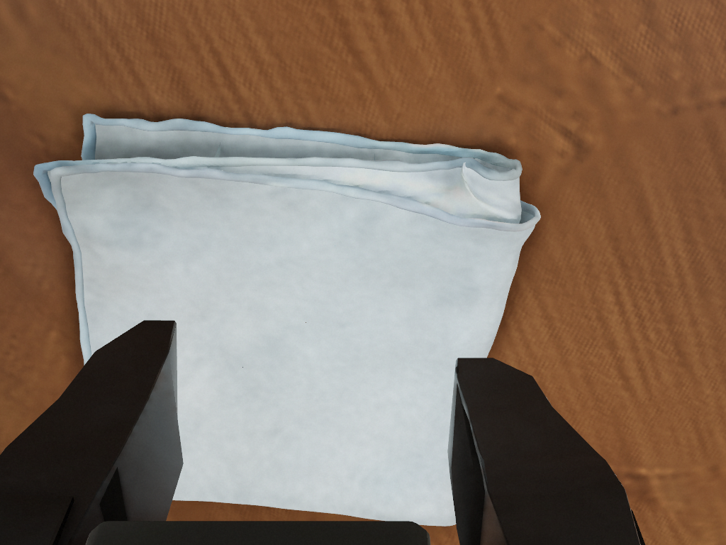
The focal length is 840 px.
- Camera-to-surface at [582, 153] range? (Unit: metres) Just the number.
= 0.196
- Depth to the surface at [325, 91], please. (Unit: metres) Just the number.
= 0.188
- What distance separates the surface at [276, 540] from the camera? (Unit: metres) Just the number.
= 0.068
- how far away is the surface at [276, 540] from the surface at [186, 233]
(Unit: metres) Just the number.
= 0.135
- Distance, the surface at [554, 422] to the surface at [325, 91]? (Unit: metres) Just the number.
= 0.100
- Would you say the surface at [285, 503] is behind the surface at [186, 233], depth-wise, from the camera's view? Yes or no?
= yes
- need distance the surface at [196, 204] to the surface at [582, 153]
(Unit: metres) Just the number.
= 0.090
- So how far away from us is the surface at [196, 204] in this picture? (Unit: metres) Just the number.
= 0.189
